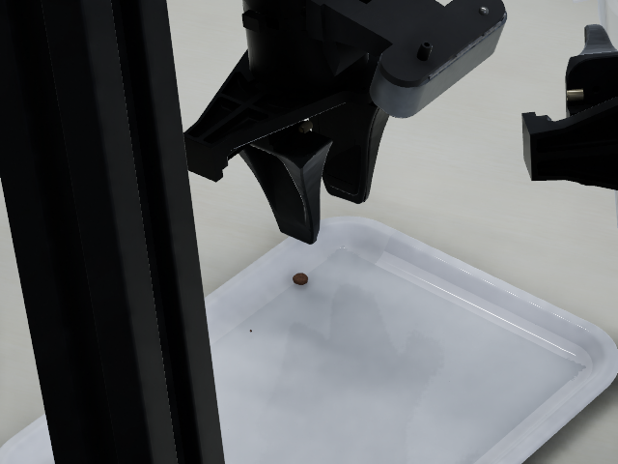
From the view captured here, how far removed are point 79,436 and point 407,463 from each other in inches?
19.32

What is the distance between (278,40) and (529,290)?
0.193 metres

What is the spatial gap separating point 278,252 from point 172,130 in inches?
24.93

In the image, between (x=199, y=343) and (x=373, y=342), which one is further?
(x=373, y=342)

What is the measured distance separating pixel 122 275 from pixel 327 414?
0.556m

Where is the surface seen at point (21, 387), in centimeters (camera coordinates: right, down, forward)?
(-14.0, 7.5, 106.8)

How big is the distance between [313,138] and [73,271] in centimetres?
54.5

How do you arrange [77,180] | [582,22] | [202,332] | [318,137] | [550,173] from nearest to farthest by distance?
[77,180] → [202,332] → [550,173] → [318,137] → [582,22]

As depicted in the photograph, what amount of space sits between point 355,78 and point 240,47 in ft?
0.909

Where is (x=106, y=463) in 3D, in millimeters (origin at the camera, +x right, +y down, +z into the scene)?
(-49, 56, 533)

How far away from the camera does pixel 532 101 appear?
4.048ft

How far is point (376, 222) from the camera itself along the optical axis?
1132mm

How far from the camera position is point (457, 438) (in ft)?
3.321

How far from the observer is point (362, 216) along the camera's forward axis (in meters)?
1.159

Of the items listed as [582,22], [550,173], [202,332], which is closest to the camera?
[202,332]

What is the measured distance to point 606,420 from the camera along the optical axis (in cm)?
102.0

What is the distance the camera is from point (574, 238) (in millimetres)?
1132

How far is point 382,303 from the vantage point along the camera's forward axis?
1.094 metres

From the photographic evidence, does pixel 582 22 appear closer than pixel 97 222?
No

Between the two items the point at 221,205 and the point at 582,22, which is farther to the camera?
the point at 582,22

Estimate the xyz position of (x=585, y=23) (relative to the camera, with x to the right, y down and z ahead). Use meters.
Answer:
(0.163, -0.123, 1.294)

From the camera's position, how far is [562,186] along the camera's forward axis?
1.168m

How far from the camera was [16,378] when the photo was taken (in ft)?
3.523
